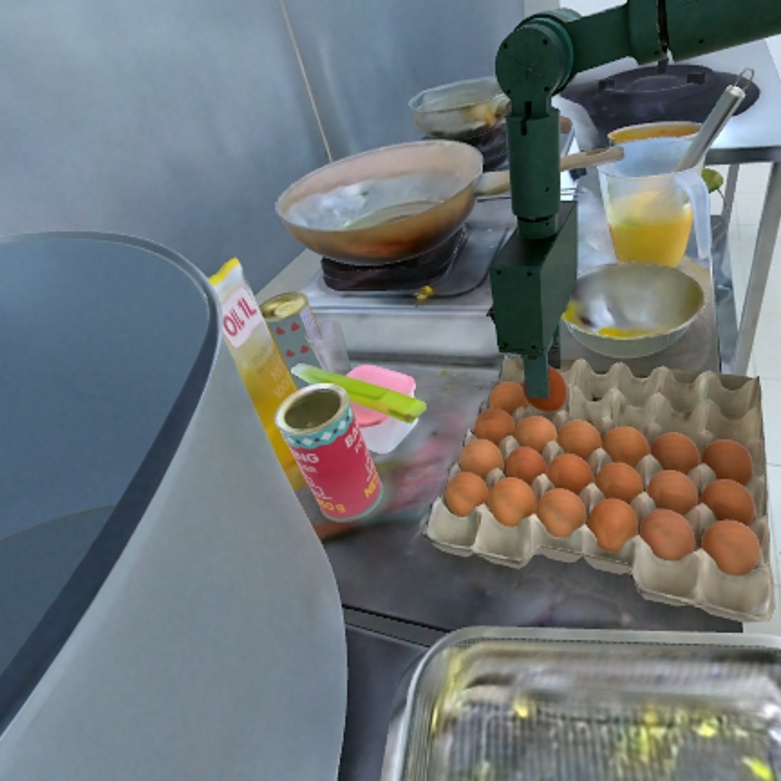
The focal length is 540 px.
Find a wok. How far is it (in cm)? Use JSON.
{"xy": [447, 178], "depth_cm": 87.2}
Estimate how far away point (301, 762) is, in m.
0.234
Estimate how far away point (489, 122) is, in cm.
100.7
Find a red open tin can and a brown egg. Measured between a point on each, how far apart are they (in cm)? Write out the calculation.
Red open tin can: at (319, 452), depth ≈ 52.0 cm
Brown egg: at (508, 503), depth ≈ 51.1 cm
Offset across the image ≈ 18.9 cm
Depth offset = 52.0 - 51.1 = 0.9 cm
Total distance = √(offset across the image² + depth offset²) = √(18.9² + 0.9²) = 18.9 cm
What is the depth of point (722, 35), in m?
0.362
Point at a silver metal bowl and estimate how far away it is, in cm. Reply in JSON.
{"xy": [613, 326], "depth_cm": 77.9}
